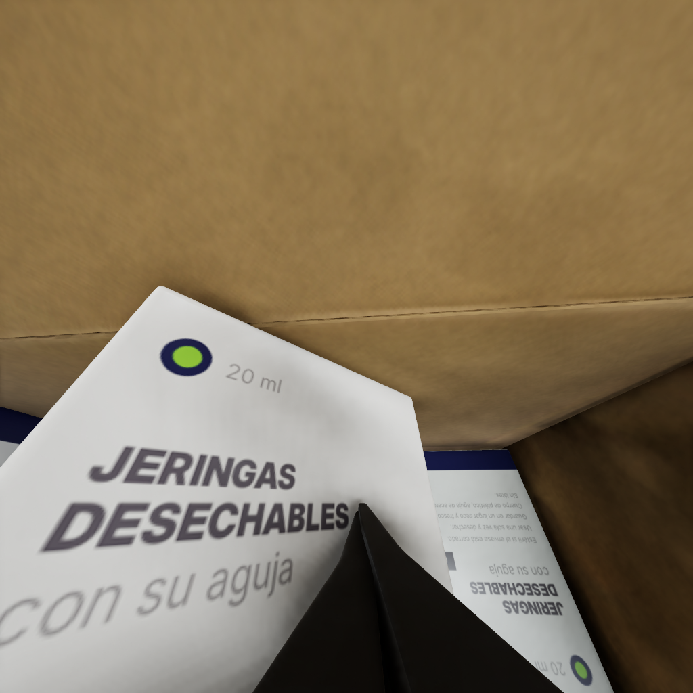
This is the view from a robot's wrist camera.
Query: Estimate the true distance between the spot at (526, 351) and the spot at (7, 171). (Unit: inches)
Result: 8.4
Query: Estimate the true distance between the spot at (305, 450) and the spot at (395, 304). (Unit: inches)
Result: 2.6
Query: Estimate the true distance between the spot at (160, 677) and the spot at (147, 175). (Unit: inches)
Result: 4.9
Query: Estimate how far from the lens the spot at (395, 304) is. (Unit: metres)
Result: 0.087
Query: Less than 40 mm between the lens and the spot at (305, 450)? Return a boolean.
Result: False
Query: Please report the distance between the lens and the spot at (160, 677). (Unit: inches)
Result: 1.5
